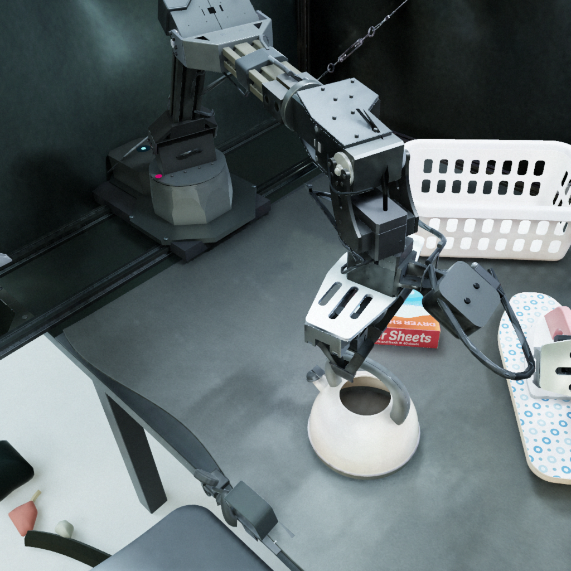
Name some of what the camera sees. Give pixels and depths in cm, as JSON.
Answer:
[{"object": "white basket", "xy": [519, 230], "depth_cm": 97.3}, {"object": "cream kettle", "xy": [345, 432], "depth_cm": 64.1}]

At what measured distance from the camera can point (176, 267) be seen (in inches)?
37.49

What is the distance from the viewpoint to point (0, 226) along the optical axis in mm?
944

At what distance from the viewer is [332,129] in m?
0.462

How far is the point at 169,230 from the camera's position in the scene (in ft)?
3.186

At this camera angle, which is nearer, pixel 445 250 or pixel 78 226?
pixel 445 250

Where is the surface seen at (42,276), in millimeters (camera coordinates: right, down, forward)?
(-379, -14, 955)

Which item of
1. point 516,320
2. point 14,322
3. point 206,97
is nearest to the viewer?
point 516,320

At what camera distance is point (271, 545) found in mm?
612

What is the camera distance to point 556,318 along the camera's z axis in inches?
27.81

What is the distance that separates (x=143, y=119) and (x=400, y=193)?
0.735m

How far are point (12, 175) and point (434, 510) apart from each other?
0.749m

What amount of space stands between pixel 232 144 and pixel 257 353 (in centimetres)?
55.1

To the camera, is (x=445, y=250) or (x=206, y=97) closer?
(x=445, y=250)

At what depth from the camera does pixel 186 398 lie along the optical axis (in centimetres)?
75.7

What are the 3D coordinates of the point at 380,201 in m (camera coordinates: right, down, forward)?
(0.075, -0.066, 0.482)

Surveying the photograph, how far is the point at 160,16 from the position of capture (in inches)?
25.97

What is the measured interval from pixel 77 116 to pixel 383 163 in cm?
69.5
